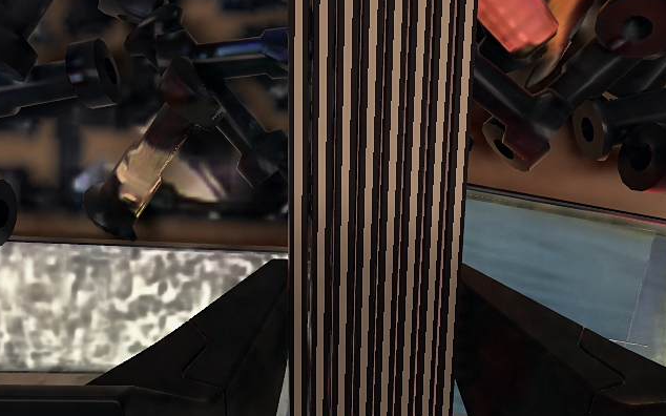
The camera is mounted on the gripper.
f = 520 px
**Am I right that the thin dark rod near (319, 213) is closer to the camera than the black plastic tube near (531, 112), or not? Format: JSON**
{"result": true}

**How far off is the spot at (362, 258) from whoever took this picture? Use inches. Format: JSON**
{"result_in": 3.5}

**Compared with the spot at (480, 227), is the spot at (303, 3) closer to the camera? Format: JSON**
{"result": true}

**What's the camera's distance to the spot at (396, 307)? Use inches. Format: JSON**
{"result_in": 3.8}

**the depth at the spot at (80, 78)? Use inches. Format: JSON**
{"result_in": 7.4}

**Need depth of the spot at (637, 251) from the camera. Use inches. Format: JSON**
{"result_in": 7.0}

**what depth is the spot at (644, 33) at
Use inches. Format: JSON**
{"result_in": 7.0}

